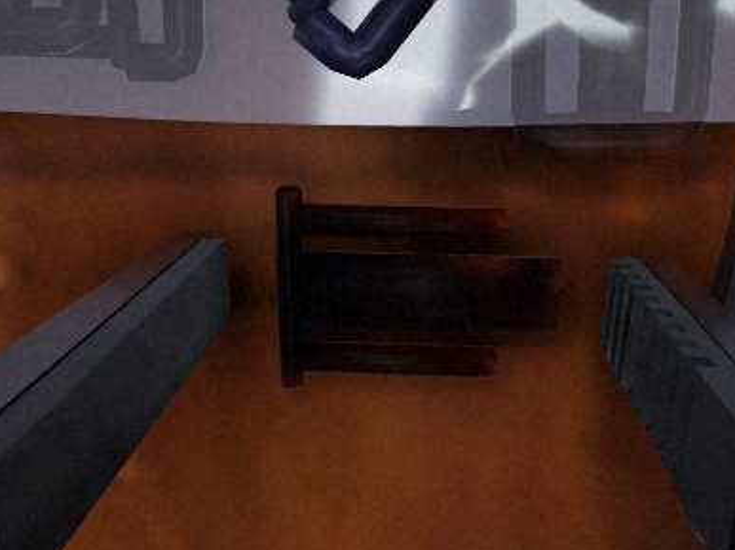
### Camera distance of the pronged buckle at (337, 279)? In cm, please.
It's about 9.9 centimeters away.

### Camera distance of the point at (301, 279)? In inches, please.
Depth: 3.9 inches.

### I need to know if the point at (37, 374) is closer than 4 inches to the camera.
Yes

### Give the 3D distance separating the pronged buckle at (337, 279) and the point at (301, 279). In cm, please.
Roughly 0.5 centimeters in a straight line.

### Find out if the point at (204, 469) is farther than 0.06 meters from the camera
Yes

